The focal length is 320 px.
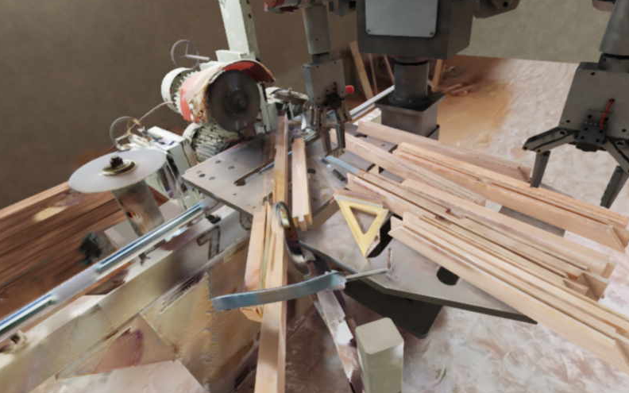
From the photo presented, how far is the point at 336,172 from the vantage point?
0.840m

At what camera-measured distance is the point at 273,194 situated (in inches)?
28.47

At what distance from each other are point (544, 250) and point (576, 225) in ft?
0.409

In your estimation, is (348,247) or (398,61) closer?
(348,247)

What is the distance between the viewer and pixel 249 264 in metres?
0.568

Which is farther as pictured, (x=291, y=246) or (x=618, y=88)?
(x=291, y=246)

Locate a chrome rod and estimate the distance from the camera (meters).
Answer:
(10,325), 0.708 meters

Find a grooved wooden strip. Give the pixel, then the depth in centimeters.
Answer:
(566, 217), 57.6 centimeters

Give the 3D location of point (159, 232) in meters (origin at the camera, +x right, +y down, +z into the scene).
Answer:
(-0.404, 0.091, 0.881)

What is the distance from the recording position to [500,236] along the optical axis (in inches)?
21.84

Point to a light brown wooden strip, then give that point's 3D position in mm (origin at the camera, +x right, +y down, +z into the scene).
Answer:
(302, 179), at (-29, -45, 801)

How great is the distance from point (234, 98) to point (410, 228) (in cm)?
68.4

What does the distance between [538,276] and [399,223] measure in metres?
0.242

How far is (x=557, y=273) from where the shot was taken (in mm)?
479

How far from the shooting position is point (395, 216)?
1.190 m

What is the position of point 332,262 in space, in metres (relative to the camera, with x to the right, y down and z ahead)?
(0.036, 0.126, 0.628)

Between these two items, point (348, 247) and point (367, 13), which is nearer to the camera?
point (348, 247)

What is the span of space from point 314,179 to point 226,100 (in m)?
0.391

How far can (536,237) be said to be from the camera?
0.537 m

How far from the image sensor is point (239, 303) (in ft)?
1.480
